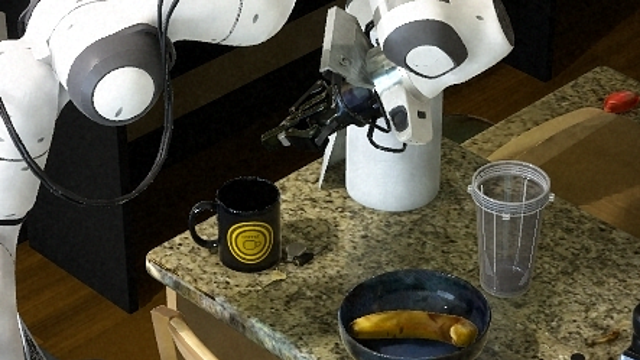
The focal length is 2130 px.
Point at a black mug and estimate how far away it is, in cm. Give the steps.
Position in the image: (240, 203)
Opposite edges: (189, 224), (281, 224)
Apparent size = 281 - 189 = 92 px
Physical size ≈ 12.1 cm
Depth = focal length * physical size / apparent size = 2130 * 12.1 / 92 = 280.1 cm
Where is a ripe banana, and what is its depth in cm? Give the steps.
Position in the image: (363, 328)
Opposite edges: (352, 321), (478, 332)
Apparent size = sqrt((478 - 352)^2 + (332 - 321)^2) = 126 px
Physical size ≈ 15.6 cm
Depth = focal length * physical size / apparent size = 2130 * 15.6 / 126 = 263.7 cm
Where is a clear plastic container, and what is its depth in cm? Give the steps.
Position in the image: (507, 191)
Opposite edges: (507, 160), (524, 293)
Apparent size = sqrt((524 - 507)^2 + (293 - 160)^2) = 134 px
Physical size ≈ 17.4 cm
Depth = focal length * physical size / apparent size = 2130 * 17.4 / 134 = 276.6 cm
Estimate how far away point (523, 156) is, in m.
3.165
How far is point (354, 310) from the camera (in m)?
2.660
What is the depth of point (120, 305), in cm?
430.0
